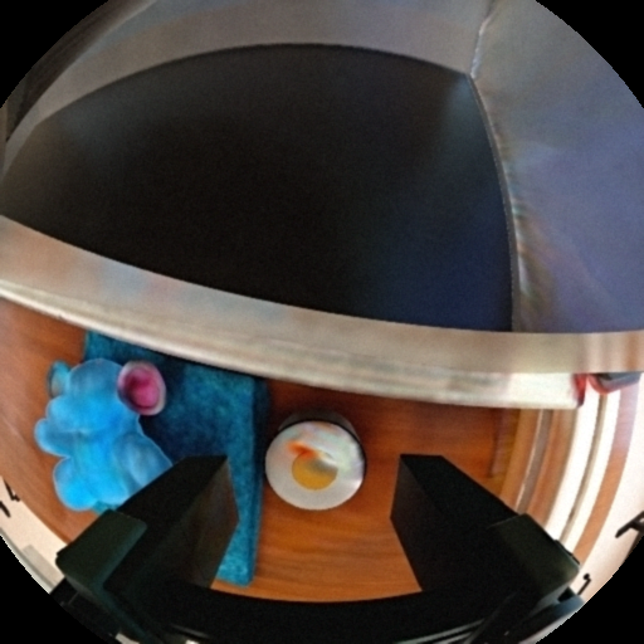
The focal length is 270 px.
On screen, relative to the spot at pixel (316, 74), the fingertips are lower.
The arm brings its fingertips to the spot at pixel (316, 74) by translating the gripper 0.0 cm left, 15.1 cm up and 1.7 cm forward.
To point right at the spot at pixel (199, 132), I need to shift 4.2 cm left and 11.6 cm up.
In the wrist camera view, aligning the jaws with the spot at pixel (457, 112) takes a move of 5.6 cm right and 13.2 cm up.
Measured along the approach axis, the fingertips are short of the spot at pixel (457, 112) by 1.4 cm.
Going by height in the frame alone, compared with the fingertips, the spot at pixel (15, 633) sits lower.
